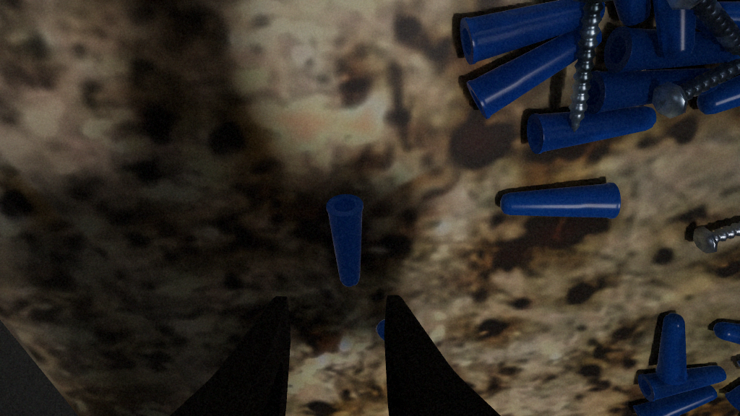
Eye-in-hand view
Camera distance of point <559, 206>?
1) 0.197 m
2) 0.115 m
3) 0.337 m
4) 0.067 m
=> 2)
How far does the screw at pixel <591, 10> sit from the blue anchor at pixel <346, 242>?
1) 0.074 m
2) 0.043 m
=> 1)
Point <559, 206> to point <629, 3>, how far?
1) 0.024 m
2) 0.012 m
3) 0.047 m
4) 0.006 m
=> 3)
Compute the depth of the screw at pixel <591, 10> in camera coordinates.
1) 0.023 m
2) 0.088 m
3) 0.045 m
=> 2)
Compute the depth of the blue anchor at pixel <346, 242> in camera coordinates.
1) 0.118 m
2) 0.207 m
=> 1)
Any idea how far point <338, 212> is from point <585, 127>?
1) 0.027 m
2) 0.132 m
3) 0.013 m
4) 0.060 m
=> 4)
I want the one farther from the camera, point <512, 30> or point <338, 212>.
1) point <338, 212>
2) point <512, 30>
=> 1)
